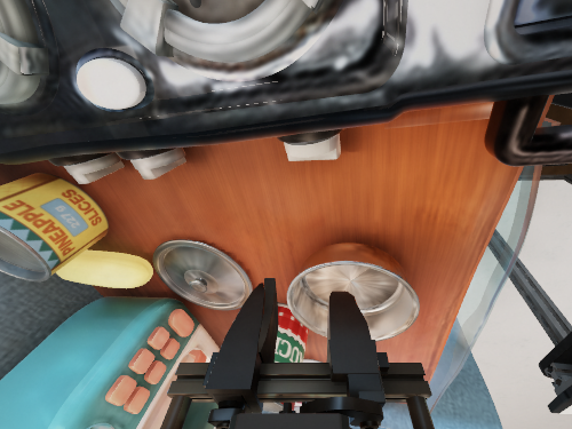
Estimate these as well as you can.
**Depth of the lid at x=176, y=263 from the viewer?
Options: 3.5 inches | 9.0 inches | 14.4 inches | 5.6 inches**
9.0 inches

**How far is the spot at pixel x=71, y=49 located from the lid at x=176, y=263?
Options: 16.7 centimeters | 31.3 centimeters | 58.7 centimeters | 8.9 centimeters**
16.7 centimeters

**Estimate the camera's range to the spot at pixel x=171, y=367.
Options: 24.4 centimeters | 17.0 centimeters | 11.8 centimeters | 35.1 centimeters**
24.4 centimeters

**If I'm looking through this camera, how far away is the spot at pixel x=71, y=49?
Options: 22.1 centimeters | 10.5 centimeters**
10.5 centimeters

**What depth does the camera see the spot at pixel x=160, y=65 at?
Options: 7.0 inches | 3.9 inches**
3.9 inches

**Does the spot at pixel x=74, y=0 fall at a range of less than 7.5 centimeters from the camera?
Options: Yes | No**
No

